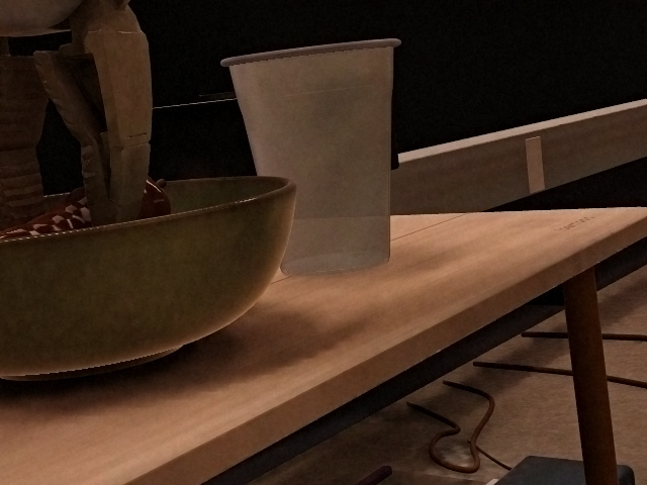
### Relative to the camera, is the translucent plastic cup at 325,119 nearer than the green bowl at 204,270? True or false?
false

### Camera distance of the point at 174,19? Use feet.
around 5.0 feet

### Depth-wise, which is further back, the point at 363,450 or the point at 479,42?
the point at 479,42

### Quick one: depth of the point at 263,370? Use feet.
around 1.4 feet

